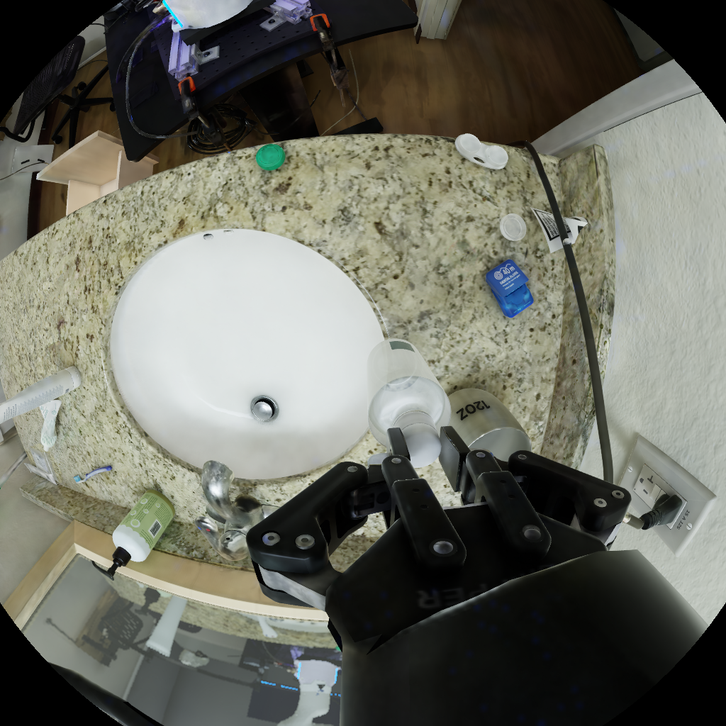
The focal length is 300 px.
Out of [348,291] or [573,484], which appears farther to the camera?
[348,291]

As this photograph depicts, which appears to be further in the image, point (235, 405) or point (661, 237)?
point (235, 405)

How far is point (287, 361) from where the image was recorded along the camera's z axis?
490 mm

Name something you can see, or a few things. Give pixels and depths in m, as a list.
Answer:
- blue floss container [507,299]: 0.297 m
- black power cable [579,286]: 0.196 m
- green soap pump bottle [150,525]: 0.340 m
- metal tap [232,512]: 0.319 m
- clear bottle [412,385]: 0.185 m

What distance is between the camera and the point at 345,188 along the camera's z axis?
280 mm

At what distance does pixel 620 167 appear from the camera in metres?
0.18

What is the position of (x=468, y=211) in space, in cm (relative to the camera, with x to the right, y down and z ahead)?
(11.5, -16.6, 28.6)

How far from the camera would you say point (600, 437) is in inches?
6.46

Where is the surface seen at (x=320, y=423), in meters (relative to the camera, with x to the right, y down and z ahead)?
(-0.072, 0.103, 0.500)

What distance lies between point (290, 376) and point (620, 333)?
0.48 m

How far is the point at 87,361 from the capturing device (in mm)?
333

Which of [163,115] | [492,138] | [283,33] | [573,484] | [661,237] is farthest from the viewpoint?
[492,138]

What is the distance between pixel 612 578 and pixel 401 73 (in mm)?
1498

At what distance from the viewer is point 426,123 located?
0.91 meters

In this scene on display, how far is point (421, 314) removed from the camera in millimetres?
320

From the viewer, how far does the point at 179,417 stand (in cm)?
46.8

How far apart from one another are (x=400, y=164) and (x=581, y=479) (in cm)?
31.9

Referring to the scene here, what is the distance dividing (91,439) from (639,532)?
801 millimetres
